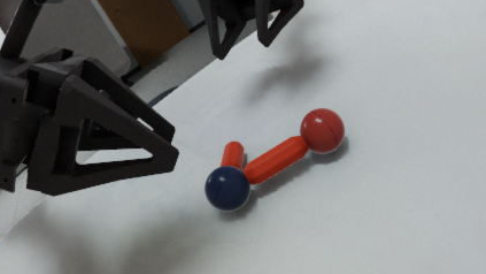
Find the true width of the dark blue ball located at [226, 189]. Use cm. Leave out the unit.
3.3

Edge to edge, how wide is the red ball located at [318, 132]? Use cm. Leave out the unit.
3.1

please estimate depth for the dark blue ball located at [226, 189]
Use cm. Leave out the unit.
22.8

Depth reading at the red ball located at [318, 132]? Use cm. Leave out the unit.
22.7

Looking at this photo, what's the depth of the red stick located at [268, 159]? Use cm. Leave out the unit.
23.7

